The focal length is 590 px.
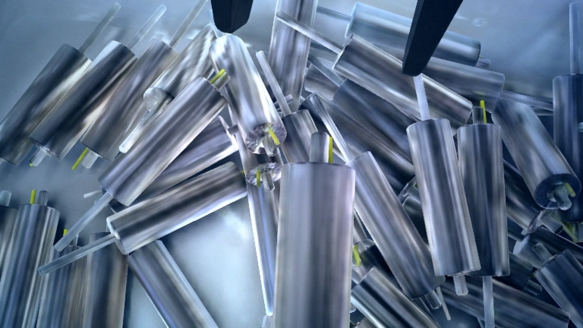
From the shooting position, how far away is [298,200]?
0.108m

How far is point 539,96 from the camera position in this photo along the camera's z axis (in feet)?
0.807

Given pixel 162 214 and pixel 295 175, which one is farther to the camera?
pixel 162 214

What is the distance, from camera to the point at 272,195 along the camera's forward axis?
0.709 ft

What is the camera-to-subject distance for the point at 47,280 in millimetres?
207

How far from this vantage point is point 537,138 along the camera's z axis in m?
0.199

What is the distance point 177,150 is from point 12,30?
0.114 metres

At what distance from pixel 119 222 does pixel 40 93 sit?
65 mm

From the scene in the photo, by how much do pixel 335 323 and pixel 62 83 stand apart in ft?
0.551

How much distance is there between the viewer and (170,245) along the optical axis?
0.225 m

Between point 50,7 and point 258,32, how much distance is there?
0.307 feet

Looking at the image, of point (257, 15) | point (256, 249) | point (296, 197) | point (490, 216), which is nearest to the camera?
point (296, 197)

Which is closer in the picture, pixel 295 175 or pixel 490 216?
pixel 295 175

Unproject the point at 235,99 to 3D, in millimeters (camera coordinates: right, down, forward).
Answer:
(-19, -22, 202)

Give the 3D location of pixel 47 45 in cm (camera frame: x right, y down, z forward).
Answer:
(-10.6, -5.2, 25.5)

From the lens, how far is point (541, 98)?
0.806ft

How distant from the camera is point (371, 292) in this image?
190 mm
